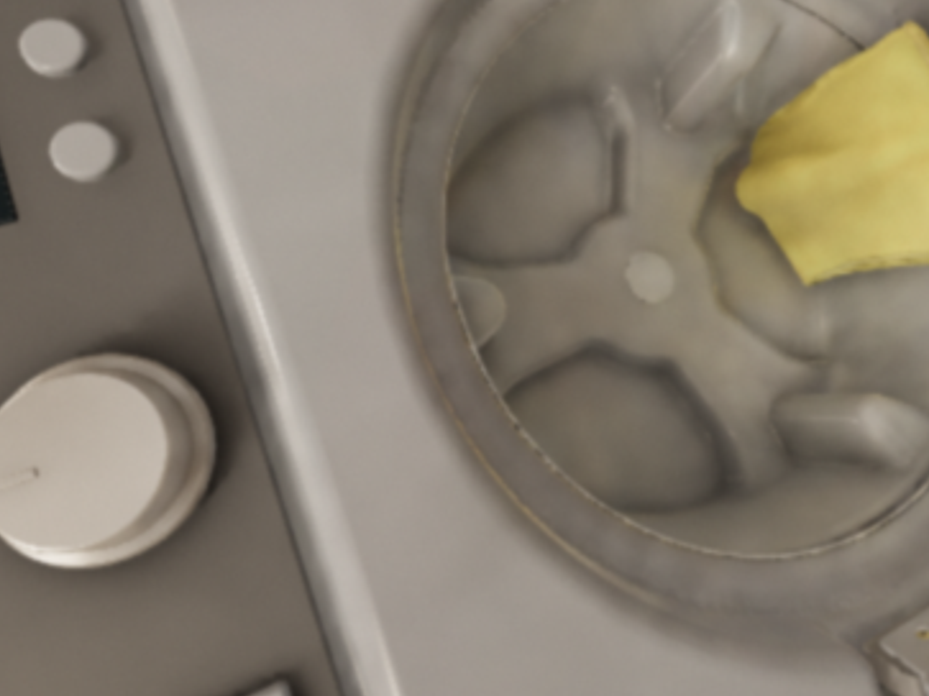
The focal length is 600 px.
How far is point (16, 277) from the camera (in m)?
0.15
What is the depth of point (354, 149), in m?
0.17
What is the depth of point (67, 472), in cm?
13.1
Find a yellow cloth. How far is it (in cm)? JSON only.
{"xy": [922, 172], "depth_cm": 25.4}
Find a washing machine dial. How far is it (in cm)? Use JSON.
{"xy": [44, 484], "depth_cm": 13.0}
